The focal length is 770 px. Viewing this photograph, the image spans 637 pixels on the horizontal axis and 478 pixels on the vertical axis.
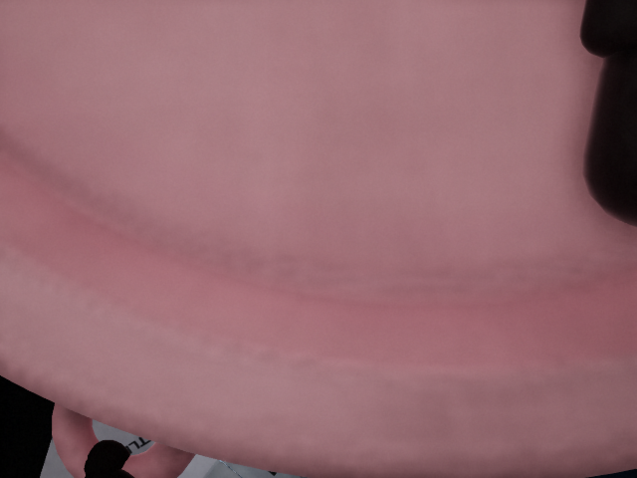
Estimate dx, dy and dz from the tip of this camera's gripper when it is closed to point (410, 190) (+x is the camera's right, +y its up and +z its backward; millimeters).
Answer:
(-2, 2, 67)

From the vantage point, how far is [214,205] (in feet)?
0.131

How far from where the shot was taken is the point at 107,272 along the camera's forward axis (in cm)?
3.6

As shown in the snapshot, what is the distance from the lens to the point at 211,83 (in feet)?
0.135

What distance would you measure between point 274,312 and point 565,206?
0.053 ft

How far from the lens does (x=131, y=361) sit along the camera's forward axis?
0.033 meters

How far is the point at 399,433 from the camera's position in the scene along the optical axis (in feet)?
0.108

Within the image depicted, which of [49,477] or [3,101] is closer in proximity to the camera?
[3,101]

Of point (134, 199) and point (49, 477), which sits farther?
point (49, 477)

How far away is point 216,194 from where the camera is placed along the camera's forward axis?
0.040m

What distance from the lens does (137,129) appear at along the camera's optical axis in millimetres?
41

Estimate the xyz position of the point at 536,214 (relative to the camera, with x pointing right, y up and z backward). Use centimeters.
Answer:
(1.1, 0.1, -4.0)

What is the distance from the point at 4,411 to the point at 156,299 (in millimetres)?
56

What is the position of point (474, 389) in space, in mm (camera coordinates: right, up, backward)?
(7, -7, -33)

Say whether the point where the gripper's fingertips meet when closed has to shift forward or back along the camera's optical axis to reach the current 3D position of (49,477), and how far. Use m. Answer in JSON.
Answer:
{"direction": "forward", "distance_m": 0.115}

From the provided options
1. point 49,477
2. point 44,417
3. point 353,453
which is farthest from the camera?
point 49,477

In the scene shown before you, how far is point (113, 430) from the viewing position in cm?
22.5

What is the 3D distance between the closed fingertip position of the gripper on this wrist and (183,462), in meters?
0.063

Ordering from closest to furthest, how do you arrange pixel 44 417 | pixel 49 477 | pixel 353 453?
pixel 353 453 → pixel 44 417 → pixel 49 477

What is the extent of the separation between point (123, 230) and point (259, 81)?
0.42 inches

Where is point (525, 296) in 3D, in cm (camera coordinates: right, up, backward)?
(1.0, -0.3, -3.8)

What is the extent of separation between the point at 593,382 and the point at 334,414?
11mm

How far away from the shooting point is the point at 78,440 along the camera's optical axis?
0.158 ft
